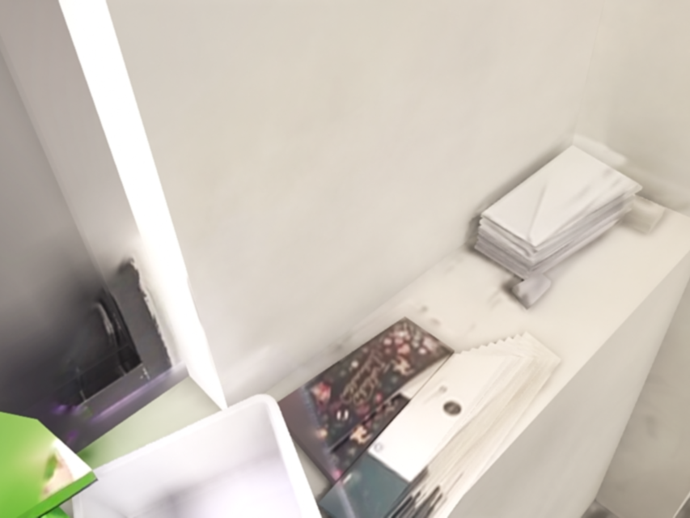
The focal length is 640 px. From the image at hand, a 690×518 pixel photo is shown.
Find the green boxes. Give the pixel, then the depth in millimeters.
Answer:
(30, 456), 649 millimeters

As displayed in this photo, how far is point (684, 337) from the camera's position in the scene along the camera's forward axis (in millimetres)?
1205

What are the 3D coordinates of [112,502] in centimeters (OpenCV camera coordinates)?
(-25.7, 26.8, 69.5)

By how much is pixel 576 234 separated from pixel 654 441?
27.07 inches

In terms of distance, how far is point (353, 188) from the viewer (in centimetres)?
77.3

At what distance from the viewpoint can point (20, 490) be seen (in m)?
0.621

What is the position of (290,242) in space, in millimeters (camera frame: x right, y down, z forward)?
(-63, -19, 739)

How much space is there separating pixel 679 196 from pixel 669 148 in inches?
3.34

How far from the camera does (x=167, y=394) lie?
857 mm

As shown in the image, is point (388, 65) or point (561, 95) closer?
point (388, 65)

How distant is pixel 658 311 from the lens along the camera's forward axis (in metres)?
1.068

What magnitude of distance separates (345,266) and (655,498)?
3.631 ft

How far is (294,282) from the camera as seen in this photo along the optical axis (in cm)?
77.9

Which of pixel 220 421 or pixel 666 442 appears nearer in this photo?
pixel 220 421

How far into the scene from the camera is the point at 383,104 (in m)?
0.737

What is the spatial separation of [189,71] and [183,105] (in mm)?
30

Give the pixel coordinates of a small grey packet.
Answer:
(529, 287)

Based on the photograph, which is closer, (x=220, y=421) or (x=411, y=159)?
(x=220, y=421)

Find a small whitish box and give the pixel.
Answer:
[646, 218]

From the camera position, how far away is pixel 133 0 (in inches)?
18.60
